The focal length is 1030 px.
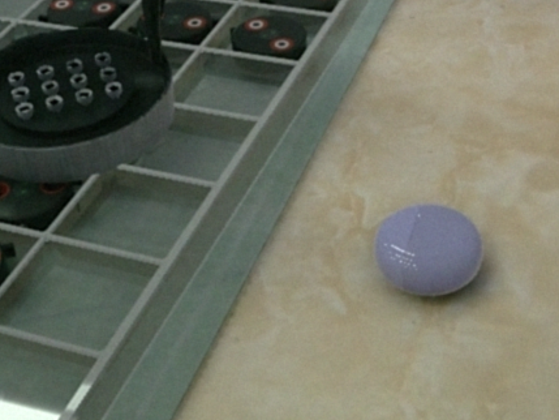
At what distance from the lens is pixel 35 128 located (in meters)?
0.52

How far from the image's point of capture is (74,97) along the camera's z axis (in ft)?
1.75

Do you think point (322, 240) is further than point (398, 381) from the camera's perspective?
Yes

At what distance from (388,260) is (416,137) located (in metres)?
0.12

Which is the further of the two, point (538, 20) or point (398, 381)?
point (538, 20)

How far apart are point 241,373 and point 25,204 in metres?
0.14

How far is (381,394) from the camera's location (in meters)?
0.43

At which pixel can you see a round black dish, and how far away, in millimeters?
(5, 163), 511 millimeters

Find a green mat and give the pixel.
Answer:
(136, 419)

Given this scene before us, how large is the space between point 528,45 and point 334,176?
6.62 inches

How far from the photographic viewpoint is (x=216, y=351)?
45.1 centimetres

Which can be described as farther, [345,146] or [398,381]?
[345,146]

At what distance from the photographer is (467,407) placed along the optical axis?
0.42 m

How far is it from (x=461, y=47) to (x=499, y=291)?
0.20 m

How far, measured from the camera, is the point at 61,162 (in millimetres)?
504

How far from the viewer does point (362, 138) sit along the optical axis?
21.89 inches

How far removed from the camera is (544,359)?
434 millimetres

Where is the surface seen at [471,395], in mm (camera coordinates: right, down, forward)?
(78, 76, 423)

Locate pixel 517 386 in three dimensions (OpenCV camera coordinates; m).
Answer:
(0.098, 0.073, 0.424)
